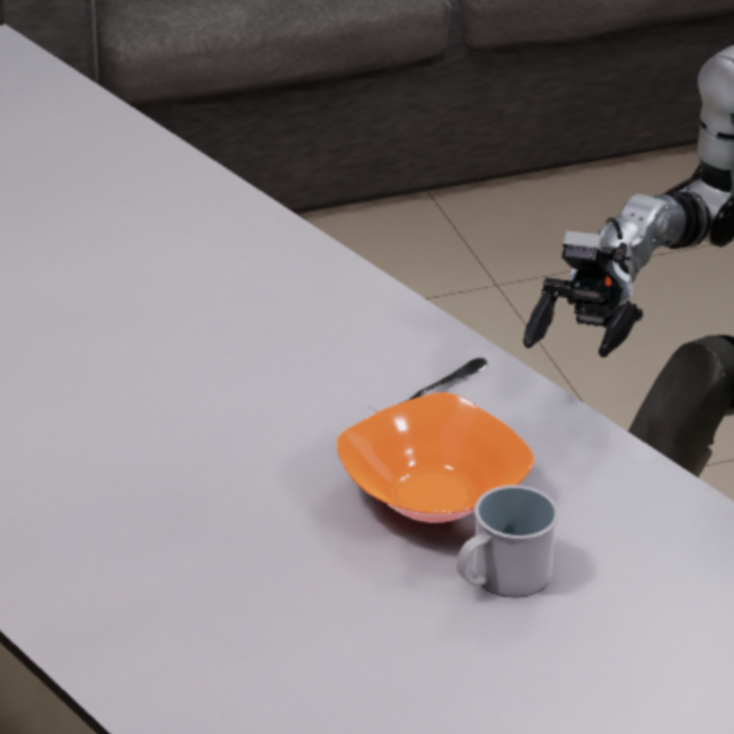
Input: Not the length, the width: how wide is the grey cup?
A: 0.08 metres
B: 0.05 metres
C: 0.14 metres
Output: A
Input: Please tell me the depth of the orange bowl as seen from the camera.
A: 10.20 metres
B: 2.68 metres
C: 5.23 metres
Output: B
